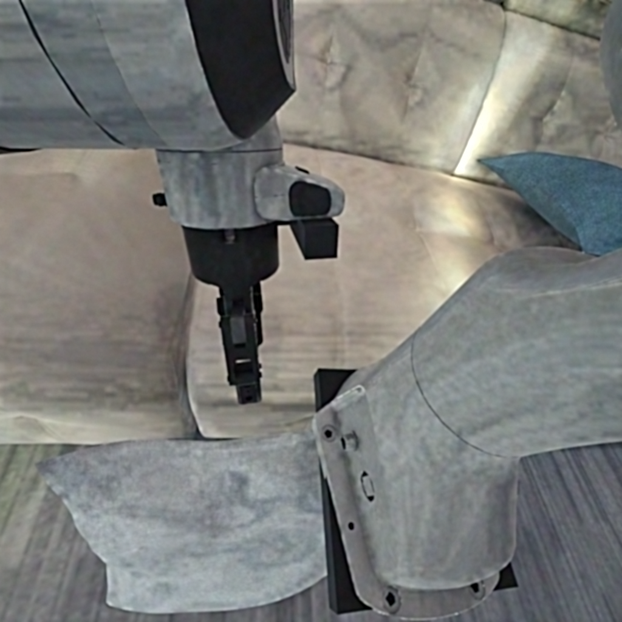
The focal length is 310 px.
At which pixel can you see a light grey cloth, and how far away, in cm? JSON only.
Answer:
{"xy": [141, 513], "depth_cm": 31.1}

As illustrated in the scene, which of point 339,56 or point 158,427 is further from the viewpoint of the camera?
point 339,56

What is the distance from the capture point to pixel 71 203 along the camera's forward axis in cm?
46.1

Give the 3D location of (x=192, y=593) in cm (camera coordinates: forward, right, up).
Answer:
(39.0, -15.2, -36.1)

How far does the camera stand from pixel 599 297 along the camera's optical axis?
10.1cm

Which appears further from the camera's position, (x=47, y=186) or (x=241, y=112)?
(x=47, y=186)

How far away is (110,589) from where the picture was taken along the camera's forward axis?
1.527 ft

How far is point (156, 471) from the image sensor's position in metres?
0.328

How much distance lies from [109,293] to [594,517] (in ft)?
3.961

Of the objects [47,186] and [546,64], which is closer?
[47,186]

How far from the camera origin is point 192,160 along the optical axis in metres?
0.184

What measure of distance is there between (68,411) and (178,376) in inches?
5.68

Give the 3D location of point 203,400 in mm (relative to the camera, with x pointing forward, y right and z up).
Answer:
(425, -150, -125)

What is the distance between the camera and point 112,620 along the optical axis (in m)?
0.502

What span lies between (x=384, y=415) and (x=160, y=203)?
235 millimetres

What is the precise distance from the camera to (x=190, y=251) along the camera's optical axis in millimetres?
232

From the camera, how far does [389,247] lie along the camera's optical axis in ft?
1.843

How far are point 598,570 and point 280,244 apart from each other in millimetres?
1048
